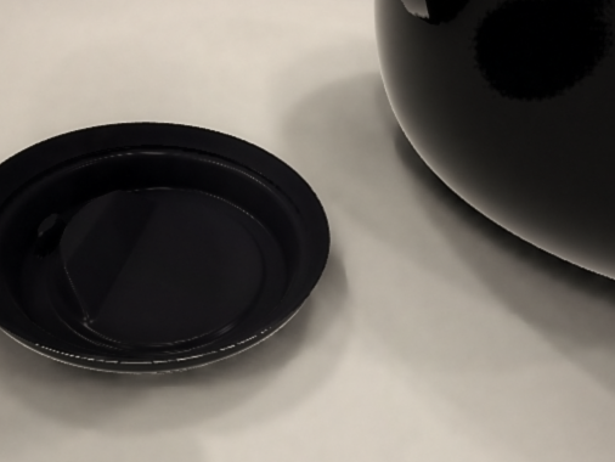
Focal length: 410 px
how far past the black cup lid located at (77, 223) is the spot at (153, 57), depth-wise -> 11.0 cm
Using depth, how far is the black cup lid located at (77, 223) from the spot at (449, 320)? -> 10.1 cm
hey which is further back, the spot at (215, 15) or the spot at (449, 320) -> the spot at (215, 15)
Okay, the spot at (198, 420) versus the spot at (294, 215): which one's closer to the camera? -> the spot at (198, 420)
